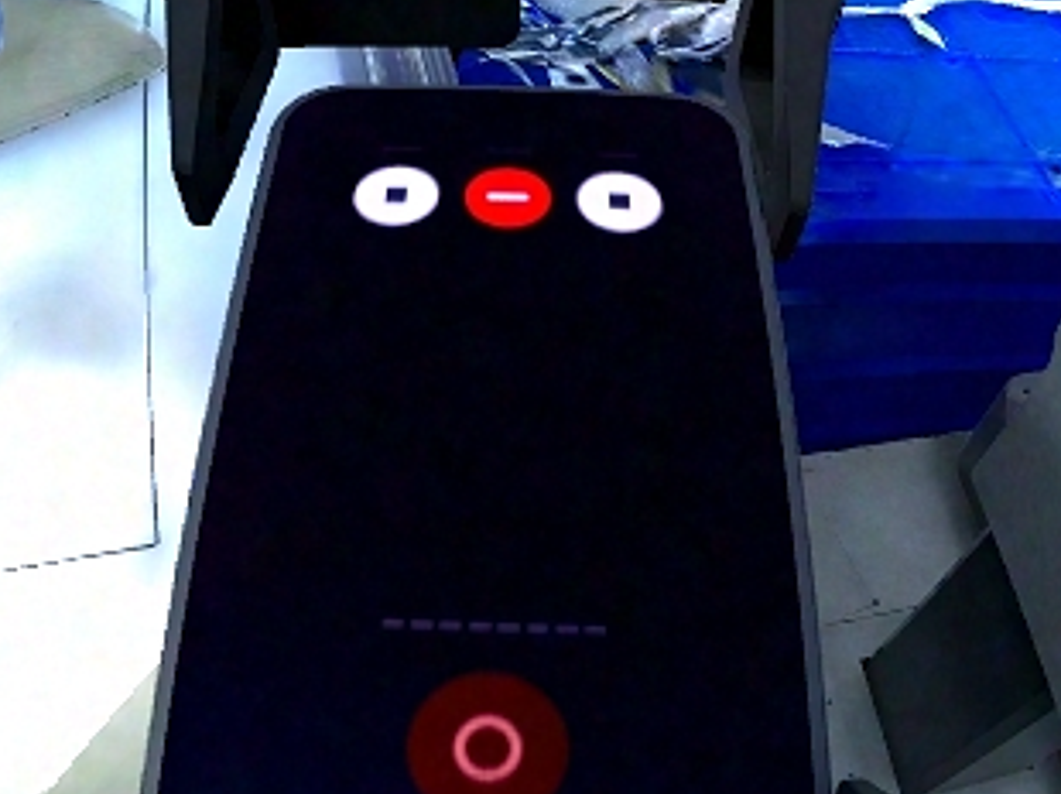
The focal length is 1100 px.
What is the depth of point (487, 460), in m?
0.13
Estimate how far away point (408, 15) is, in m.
0.21
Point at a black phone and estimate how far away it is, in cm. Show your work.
Pixel: (494, 645)
Opposite edges: (157, 672), (823, 672)
Apparent size = 823 - 157 = 666 px
Real size ~ 7.4 cm
Distance = focal length * real size / apparent size = 1100 * 7.4 / 666 = 12.2 cm
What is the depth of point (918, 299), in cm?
79.3
